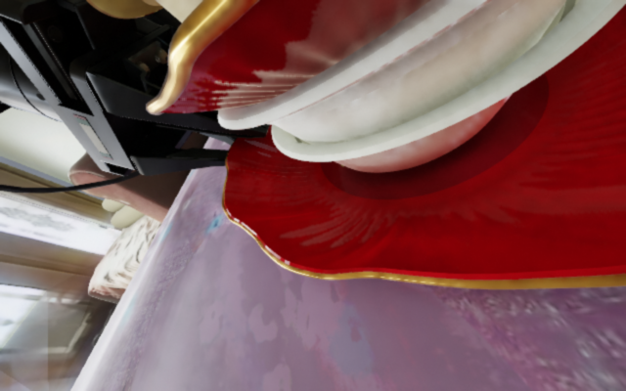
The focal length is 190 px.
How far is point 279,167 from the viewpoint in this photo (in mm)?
139

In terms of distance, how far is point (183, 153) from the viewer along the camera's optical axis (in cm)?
12.8

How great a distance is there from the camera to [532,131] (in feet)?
0.25

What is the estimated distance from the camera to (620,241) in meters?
0.03

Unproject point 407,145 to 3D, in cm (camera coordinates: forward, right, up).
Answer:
(6.8, 3.4, 1.8)

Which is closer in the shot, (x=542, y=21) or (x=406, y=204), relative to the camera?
(x=542, y=21)

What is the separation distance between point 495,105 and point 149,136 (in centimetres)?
18.6

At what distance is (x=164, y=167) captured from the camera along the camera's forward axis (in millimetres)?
132

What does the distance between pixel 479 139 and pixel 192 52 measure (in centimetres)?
10.9

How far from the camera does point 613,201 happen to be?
0.122 feet

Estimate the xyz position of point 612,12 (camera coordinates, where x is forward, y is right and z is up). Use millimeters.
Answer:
(40, 64, 39)

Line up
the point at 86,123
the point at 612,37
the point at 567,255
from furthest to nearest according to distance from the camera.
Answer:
the point at 86,123 → the point at 612,37 → the point at 567,255

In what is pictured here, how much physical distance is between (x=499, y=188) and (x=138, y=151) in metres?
0.19

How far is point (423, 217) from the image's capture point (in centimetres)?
7.6

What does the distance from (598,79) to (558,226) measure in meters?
0.07

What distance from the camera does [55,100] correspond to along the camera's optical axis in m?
0.09

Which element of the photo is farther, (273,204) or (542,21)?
(273,204)
